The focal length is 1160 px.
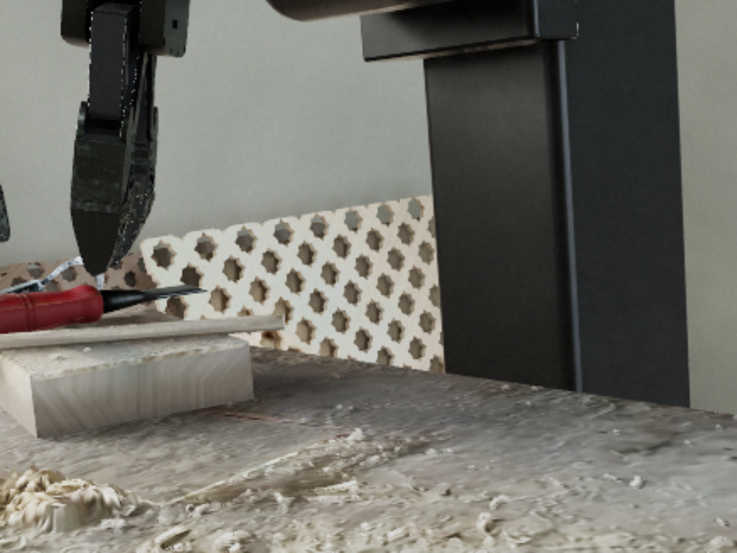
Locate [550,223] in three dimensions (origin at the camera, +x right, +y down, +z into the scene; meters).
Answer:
(0.145, -0.043, 0.933)

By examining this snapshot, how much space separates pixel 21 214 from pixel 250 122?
1.760 ft

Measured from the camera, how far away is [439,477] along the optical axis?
47.6cm

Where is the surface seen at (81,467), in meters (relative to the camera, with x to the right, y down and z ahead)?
(-0.132, 0.088, 0.528)

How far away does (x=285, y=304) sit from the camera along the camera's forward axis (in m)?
2.145

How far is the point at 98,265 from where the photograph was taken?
631mm

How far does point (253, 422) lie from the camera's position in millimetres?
587

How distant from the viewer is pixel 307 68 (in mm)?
2434

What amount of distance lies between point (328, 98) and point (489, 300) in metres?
1.548

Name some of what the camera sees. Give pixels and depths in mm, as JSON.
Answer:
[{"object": "pale lattice panel", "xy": [338, 302], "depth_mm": 2198}, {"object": "wooden block", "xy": [46, 397], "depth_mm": 585}]

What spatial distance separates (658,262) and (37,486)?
2.178 feet

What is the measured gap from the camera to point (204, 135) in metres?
2.265

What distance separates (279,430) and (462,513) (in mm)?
157

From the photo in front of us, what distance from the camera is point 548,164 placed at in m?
0.926

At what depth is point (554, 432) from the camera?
0.530 meters
